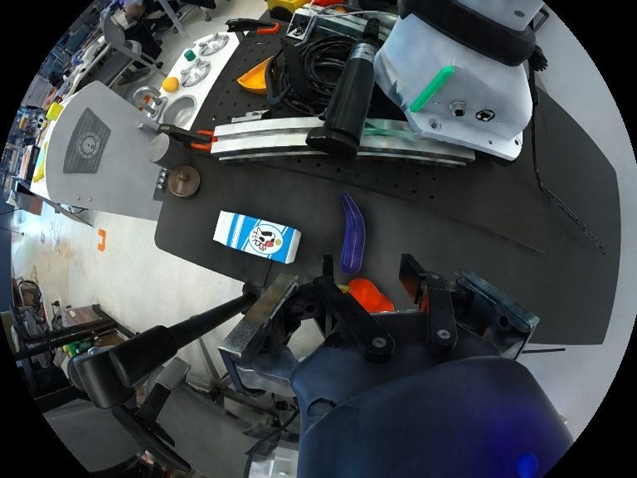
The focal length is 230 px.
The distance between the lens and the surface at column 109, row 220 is 109.3 cm.
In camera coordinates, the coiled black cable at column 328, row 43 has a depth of 24.3 cm.
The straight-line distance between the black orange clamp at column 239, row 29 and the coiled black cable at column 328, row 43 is 21.2 cm.
